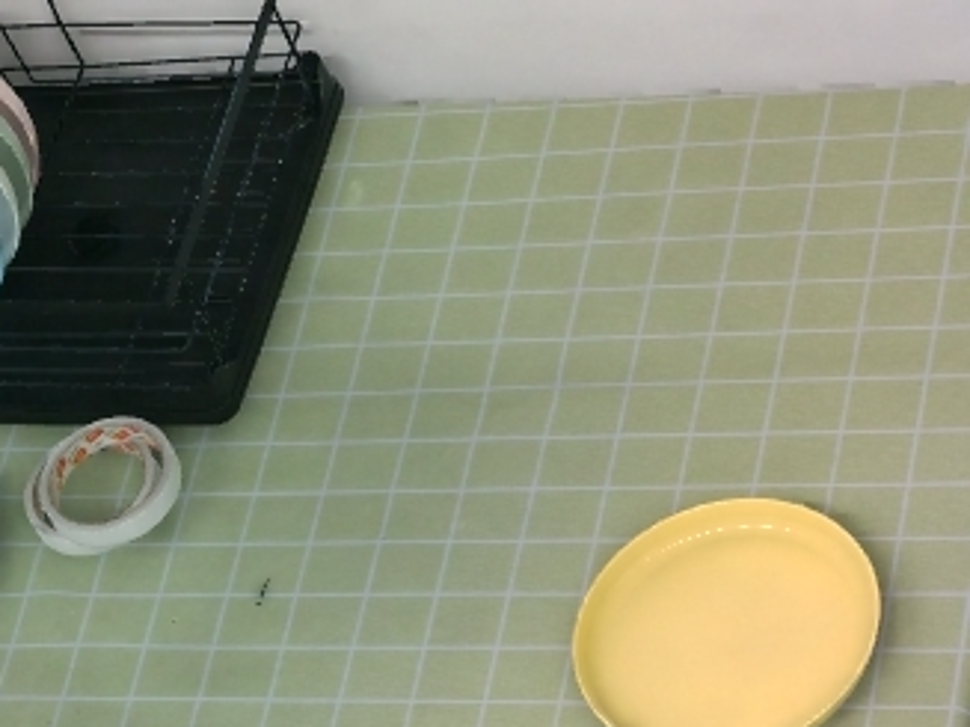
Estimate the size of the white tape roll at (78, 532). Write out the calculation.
Actual span ≈ 9.2 cm
Opposite edges: (59, 533), (159, 433)
Span in the image = √((159 − 59)² + (533 − 433)²) = 141 px
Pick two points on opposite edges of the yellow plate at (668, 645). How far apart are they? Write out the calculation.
Actual span ≈ 18.0 cm
Opposite edges: (576, 630), (878, 630)
Span in the image = 878 − 576 = 302 px
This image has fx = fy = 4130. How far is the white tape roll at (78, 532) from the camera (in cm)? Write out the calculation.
Depth = focal length × actual span ÷ span in the image = 4130 × 9.2 ÷ 141 = 269.5 cm
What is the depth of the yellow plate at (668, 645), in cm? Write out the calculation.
Depth = focal length × actual span ÷ span in the image = 4130 × 18.0 ÷ 302 = 246.2 cm
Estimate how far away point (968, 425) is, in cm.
247.1
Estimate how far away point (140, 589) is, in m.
2.646
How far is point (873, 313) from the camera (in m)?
2.549
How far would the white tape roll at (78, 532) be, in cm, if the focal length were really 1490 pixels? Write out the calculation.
Depth = focal length × actual span ÷ span in the image = 1490 × 9.2 ÷ 141 = 97.2 cm
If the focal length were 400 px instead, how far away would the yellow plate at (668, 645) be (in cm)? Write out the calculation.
Depth = focal length × actual span ÷ span in the image = 400 × 18.0 ÷ 302 = 23.8 cm
